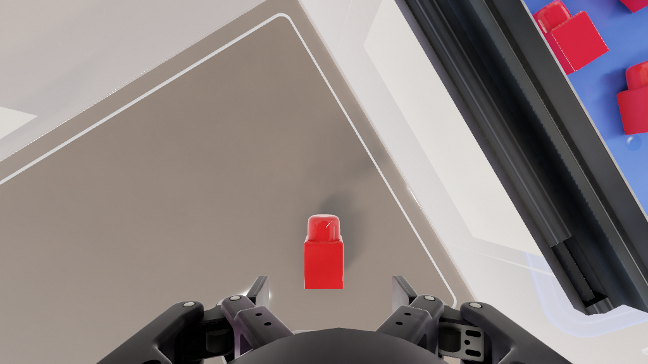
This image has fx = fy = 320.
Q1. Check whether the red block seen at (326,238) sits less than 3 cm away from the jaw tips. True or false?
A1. False

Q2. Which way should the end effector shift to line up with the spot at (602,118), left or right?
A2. Right

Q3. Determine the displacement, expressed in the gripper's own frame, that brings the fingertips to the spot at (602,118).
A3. Right 24.4 cm / up 12.0 cm / forward 8.9 cm

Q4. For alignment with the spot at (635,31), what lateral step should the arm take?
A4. Right 27.1 cm

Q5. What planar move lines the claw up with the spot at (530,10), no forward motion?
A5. Right 17.8 cm / up 21.4 cm

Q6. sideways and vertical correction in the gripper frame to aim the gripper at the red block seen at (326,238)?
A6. Left 0.1 cm / up 1.8 cm

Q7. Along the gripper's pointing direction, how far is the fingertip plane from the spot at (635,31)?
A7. About 8.7 cm

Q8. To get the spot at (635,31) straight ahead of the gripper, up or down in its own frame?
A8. Up

